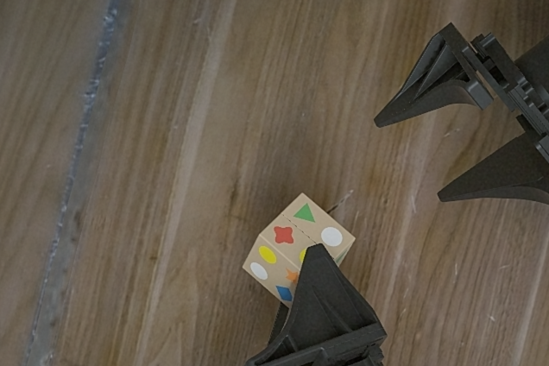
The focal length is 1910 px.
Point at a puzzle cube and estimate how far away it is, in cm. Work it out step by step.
Pixel: (275, 263)
Edges: (265, 288), (329, 215)
Apparent size = sqrt((329 - 265)**2 + (288 - 215)**2) = 97 px
True size ~ 6.9 cm
Depth = focal length * true size / apparent size = 1910 * 6.9 / 97 = 135.9 cm
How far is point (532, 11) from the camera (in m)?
1.48
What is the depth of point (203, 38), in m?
1.50
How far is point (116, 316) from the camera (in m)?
1.48
